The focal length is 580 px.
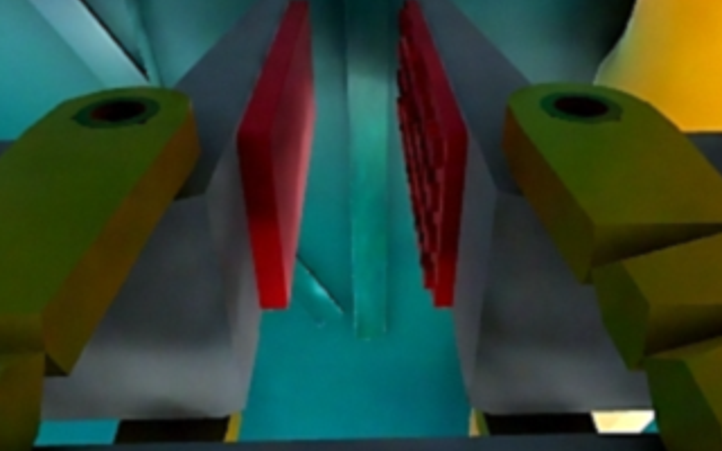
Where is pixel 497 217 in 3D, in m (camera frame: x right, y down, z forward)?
(0.010, -0.001, 0.043)

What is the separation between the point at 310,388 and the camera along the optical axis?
0.169 meters

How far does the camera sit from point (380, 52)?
0.113m

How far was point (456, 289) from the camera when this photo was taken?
2.41 inches

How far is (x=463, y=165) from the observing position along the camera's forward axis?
55 millimetres

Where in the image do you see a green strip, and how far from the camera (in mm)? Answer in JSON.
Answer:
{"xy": [371, 75], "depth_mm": 116}

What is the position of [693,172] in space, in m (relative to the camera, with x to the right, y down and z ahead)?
(0.020, -0.003, 0.035)

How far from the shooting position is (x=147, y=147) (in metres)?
0.039

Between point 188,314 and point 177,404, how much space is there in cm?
1.1

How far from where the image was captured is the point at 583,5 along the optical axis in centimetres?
11.1

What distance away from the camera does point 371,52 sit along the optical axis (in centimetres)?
11.3

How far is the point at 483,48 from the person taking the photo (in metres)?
0.072
